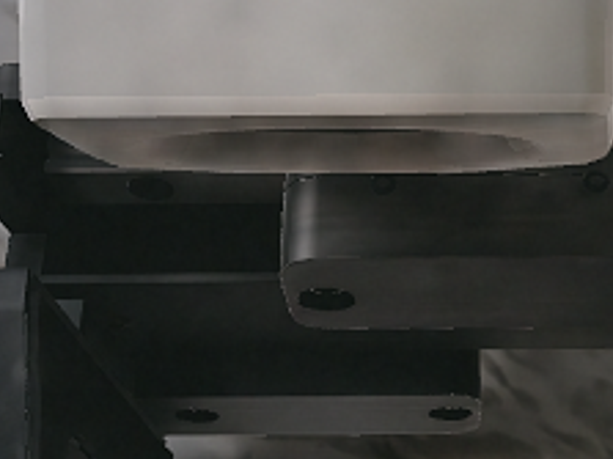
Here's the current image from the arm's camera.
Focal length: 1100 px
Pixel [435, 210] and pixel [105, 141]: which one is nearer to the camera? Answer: Pixel [105, 141].
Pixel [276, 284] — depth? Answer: 14.5cm.
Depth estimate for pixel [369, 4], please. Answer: 5.4cm.
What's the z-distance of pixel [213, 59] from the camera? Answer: 5.5cm.
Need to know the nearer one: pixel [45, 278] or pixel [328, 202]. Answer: Pixel [328, 202].
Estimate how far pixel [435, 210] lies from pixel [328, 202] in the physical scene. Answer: 1.2cm.
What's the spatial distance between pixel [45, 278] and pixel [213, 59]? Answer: 9.8cm.
